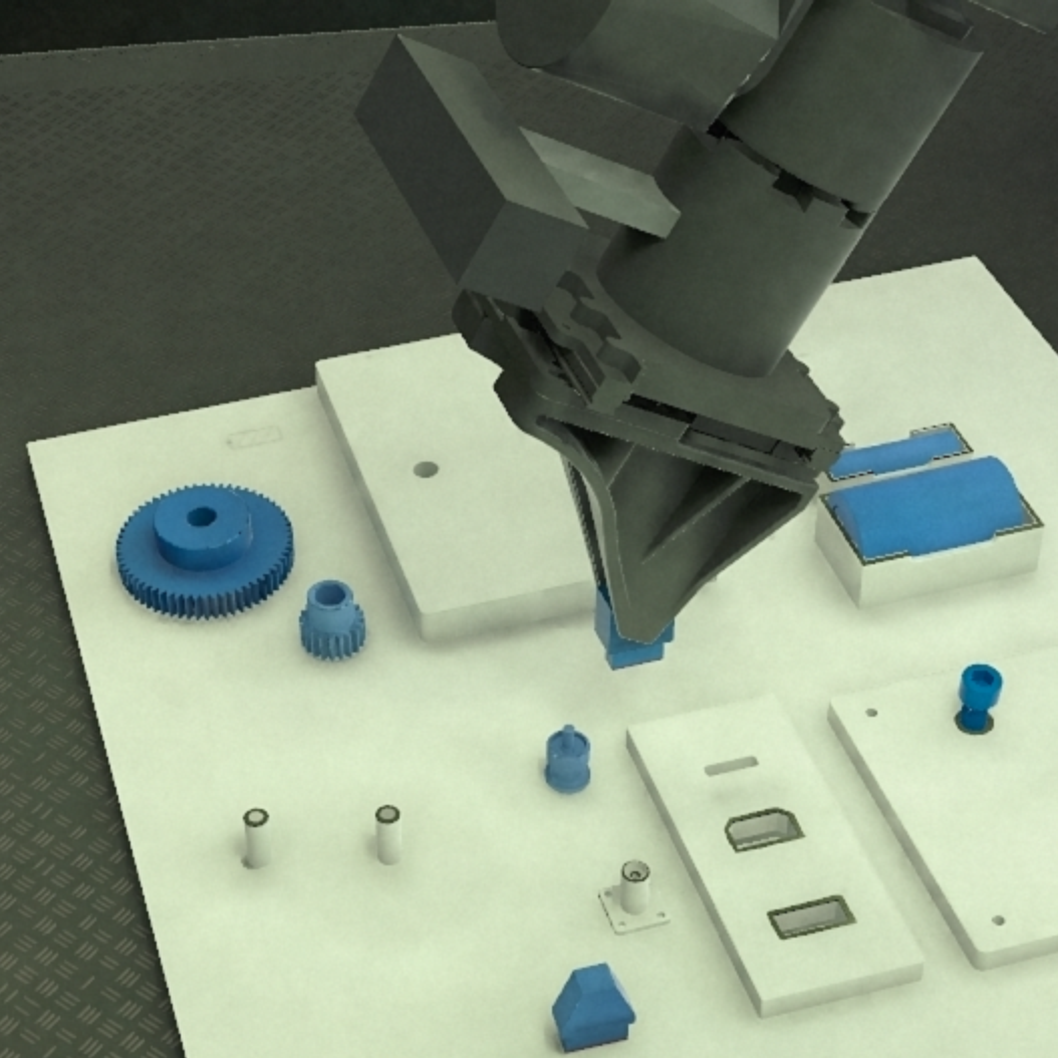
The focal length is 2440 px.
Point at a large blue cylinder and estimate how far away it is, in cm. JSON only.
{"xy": [922, 508], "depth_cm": 81.6}
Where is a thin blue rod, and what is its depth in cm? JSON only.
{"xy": [896, 462], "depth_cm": 86.3}
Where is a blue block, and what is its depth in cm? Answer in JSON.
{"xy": [605, 631], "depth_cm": 74.2}
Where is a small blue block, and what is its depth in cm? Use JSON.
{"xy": [587, 998], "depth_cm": 67.5}
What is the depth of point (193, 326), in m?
0.982
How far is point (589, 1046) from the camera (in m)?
0.691
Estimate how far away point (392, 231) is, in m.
1.026
